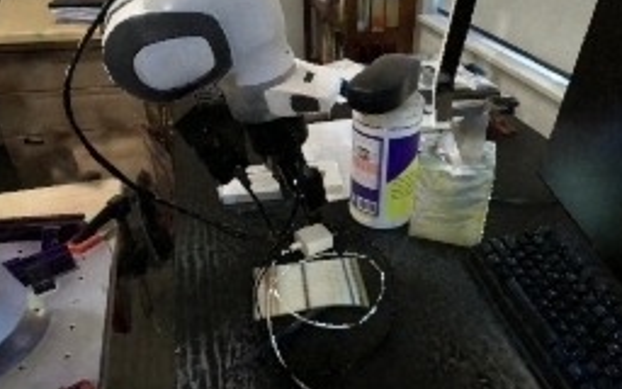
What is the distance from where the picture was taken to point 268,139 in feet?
1.794

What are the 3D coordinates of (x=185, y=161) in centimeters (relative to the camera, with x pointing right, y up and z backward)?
(-22.3, 7.2, -94.5)

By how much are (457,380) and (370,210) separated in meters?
0.287

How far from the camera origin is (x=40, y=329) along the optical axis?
22.75 inches

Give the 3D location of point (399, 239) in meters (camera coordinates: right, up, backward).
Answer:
(0.153, -0.065, -0.725)

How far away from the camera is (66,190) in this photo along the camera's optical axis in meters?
0.828

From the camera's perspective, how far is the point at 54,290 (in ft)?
2.056

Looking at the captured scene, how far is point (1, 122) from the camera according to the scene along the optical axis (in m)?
1.818

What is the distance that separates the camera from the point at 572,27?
1072mm

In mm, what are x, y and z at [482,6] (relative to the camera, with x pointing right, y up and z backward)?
(592, 634, -1443)

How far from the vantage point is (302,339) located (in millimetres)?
584

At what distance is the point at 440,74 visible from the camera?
96.3 cm

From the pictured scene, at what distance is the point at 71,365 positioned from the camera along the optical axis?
1.756 ft
